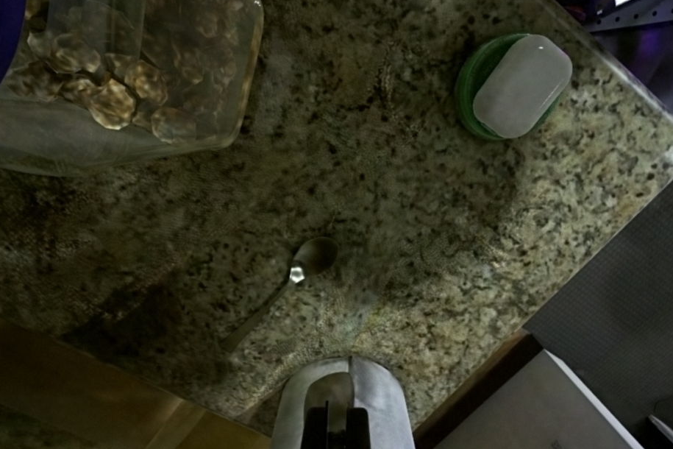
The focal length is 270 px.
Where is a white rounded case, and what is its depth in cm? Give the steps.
Pixel: (526, 90)
Endpoints: (496, 67), (547, 108)
Size in the image = sqrt((547 - 496)**2 + (108 - 67)**2) = 65 px
Real size ~ 4.4 cm
Distance from the camera = focal length * real size / size in the image = 270 * 4.4 / 65 = 18.3 cm
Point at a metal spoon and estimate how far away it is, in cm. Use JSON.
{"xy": [310, 266], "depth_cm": 24.7}
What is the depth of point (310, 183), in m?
0.230
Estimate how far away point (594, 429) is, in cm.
105.1
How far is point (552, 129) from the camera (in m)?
0.219
